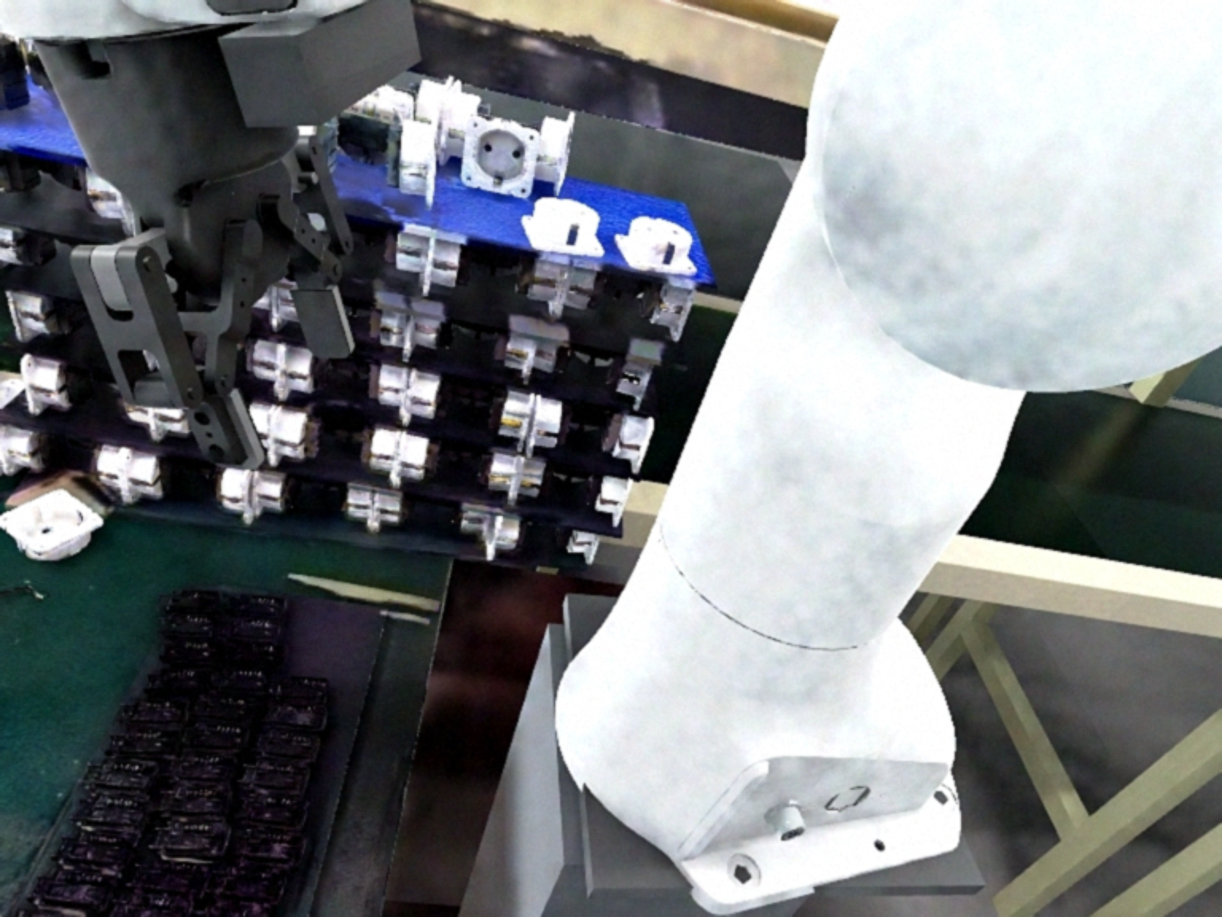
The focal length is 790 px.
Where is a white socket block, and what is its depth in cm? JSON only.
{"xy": [667, 236], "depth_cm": 51.2}
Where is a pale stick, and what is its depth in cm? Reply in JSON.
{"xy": [344, 588], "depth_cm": 57.1}
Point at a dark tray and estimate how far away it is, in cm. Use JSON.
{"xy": [319, 639], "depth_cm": 53.2}
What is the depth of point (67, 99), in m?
0.264
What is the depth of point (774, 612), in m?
0.296
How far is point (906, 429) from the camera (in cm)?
26.4
